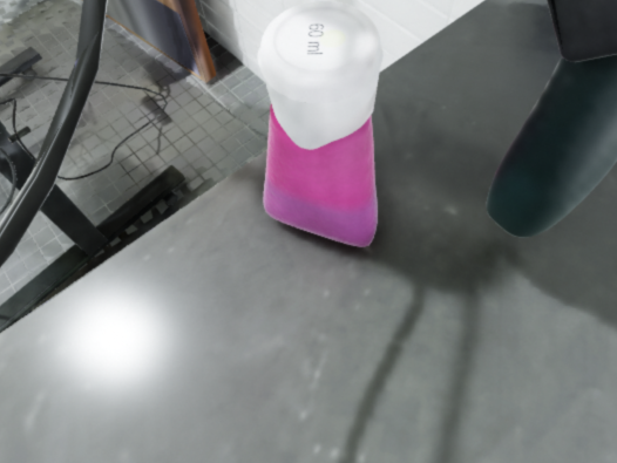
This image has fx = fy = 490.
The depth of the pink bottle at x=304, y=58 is 149 millimeters.
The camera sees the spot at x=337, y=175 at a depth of 184 millimeters.
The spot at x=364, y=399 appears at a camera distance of 200 millimeters.
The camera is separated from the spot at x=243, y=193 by 249 millimeters.
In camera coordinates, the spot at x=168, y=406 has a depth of 203 millimeters.
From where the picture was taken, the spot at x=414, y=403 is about 198 millimeters away.
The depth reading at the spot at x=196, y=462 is 193 millimeters.
